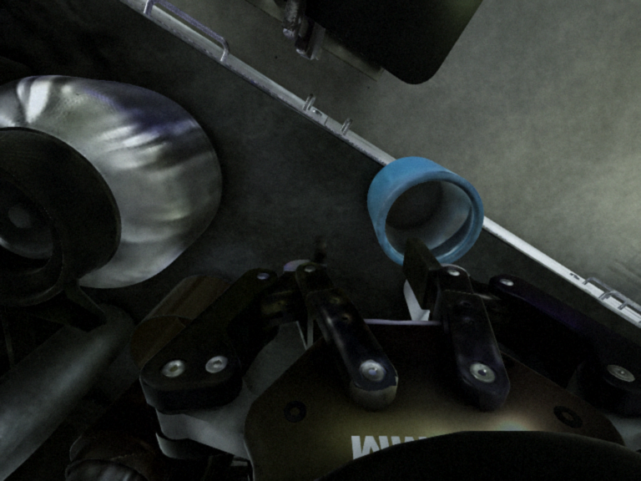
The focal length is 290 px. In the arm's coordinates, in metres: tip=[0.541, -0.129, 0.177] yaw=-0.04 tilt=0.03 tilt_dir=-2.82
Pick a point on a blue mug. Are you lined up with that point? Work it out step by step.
Blue mug: pixel (418, 197)
Going straight down, the gripper lands at: (349, 185)
Gap right in the image ≈ 0.071 m
Gap up in the image ≈ -0.008 m
Image right, in the arm's axes = (cos(yaw), sin(yaw)) = (cos(-0.04), sin(-0.04)) = (0.999, -0.040)
Image up, in the arm's axes = (-sin(yaw), cos(yaw)) = (0.040, 0.999)
Move = gap right × image right + gap up × image up = 0.071 × (0.999, -0.040) + (-0.008) × (0.040, 0.999) = (0.071, -0.011) m
Target = tip + move = (0.541, -0.129) + (0.071, -0.011) = (0.612, -0.140) m
Length of the move = √(0.071² + (-0.011)²) = 0.072 m
Lined up (within 0.02 m)? 0.072 ≥ 0.02, so no
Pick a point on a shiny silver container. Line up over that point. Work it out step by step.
Shiny silver container: pixel (94, 137)
Going straight down, the gripper lands at: (349, 185)
Gap right in the image ≈ -0.170 m
Gap up in the image ≈ 0.053 m
Image right, in the arm's axes = (cos(yaw), sin(yaw)) = (cos(-0.04), sin(-0.04)) = (0.999, -0.040)
Image up, in the arm's axes = (-sin(yaw), cos(yaw)) = (0.040, 0.999)
Move = gap right × image right + gap up × image up = -0.170 × (0.999, -0.040) + 0.053 × (0.040, 0.999) = (-0.168, 0.060) m
Target = tip + move = (0.541, -0.129) + (-0.168, 0.060) = (0.373, -0.069) m
Length of the move = √((-0.168)² + 0.060²) = 0.178 m
Lined up before moving (within 0.02 m)? 0.178 ≥ 0.02, so no
